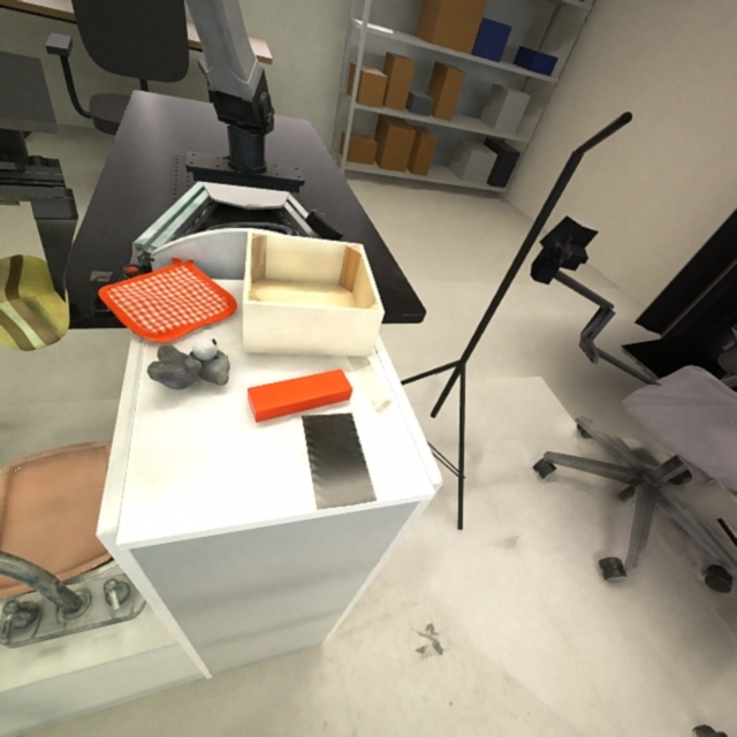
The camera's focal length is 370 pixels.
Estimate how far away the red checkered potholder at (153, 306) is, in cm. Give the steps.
True size ~ 10.7 cm
Edges: (121, 321), (213, 281)
Size in pixels = sqrt((213 - 121)**2 + (321 - 281)**2) = 100 px
Distance = focal length * true size / size in pixels = 370 * 10.7 / 100 = 39.6 cm
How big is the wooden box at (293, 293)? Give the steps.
True size ~ 13.1 cm
Edges: (244, 291), (379, 297)
Size in pixels = sqrt((379 - 244)**2 + (297 - 291)**2) = 135 px
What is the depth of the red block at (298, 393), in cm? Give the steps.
True size ~ 9.2 cm
Edges: (250, 405), (348, 381)
Size in pixels = sqrt((348 - 250)**2 + (405 - 381)**2) = 101 px
Distance = focal length * true size / size in pixels = 370 * 9.2 / 101 = 33.7 cm
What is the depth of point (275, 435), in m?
0.316
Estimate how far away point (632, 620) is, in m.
1.094
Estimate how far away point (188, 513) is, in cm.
25.8
